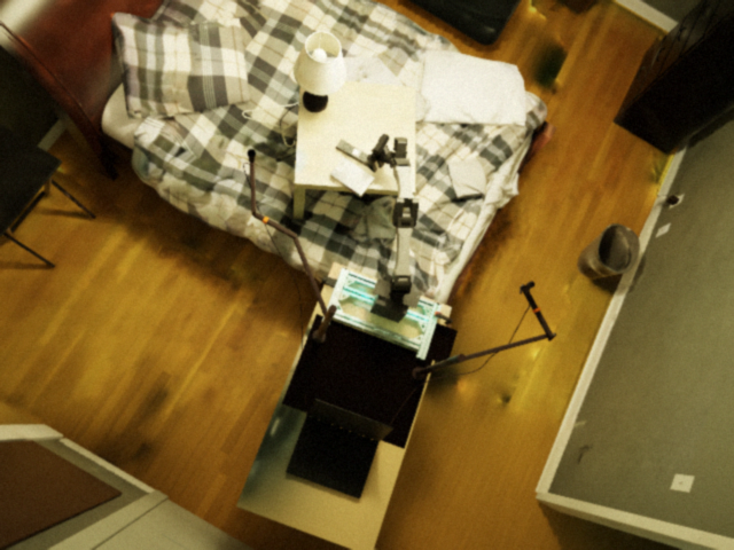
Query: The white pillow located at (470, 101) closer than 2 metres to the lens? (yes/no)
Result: no
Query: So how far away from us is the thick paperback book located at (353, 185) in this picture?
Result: 2.63 metres
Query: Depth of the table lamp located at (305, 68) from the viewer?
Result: 2.40 metres
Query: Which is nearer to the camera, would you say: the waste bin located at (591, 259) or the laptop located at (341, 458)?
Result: the laptop
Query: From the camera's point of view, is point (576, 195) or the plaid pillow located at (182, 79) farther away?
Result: point (576, 195)
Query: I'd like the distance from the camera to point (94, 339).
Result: 3.35 metres
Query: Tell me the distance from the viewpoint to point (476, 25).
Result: 3.82 metres
